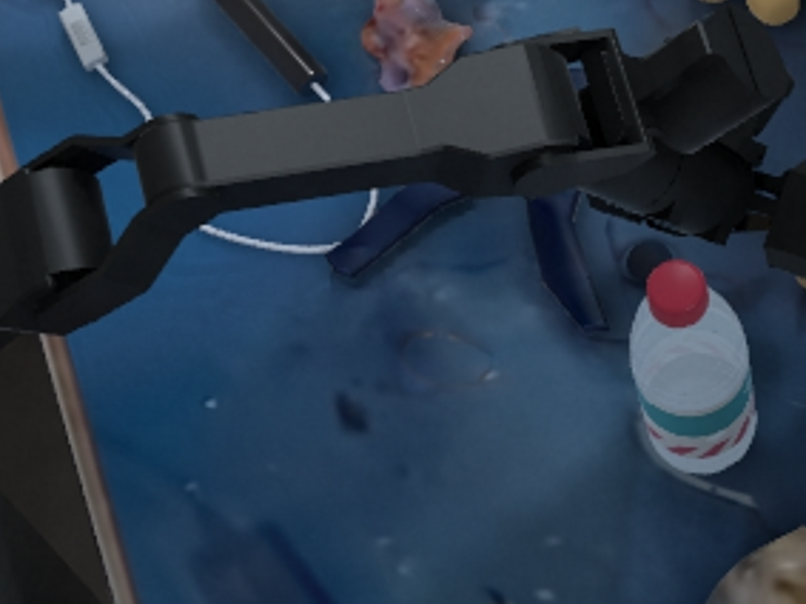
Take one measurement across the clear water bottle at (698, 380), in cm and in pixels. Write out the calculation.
Physical size ≈ 6.2 cm
Edges: (638, 393), (748, 371)
Size in pixels = √((748 − 638)² + (393 − 371)²) = 112 px
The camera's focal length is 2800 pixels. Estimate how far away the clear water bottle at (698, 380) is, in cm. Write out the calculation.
Distance from the camera = focal length × physical size ÷ size in pixels = 2800 × 6.2 ÷ 112 = 155.0 cm
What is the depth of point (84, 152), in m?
1.448
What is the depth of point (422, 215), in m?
1.711
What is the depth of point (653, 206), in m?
1.514
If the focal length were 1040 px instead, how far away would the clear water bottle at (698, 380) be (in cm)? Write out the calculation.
Distance from the camera = focal length × physical size ÷ size in pixels = 1040 × 6.2 ÷ 112 = 57.6 cm
